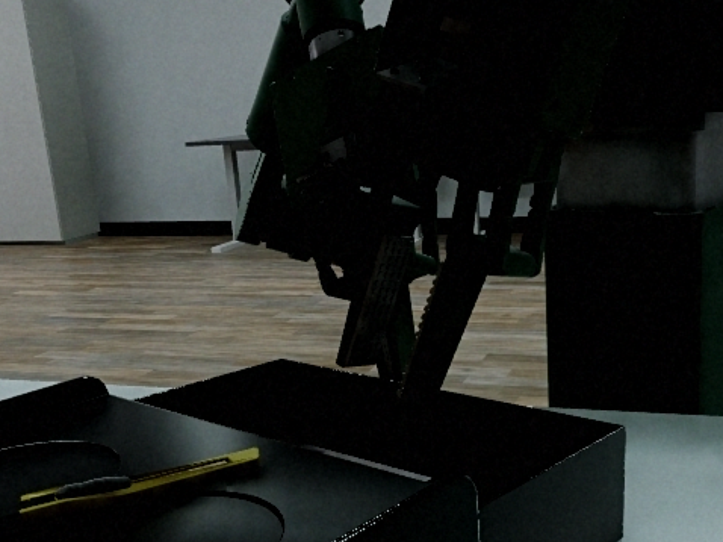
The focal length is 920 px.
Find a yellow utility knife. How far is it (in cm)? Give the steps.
Pixel: (38, 513)
Edges: (1, 520), (258, 450)
Span in pixels = √((258 - 1)² + (520 - 450)²) = 266 px
Actual span ≈ 9.8 cm
Depth = focal length × actual span / span in pixels = 920 × 9.8 / 266 = 33.9 cm
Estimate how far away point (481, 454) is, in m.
0.49
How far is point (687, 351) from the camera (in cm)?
76.5
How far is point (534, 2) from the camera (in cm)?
36.8
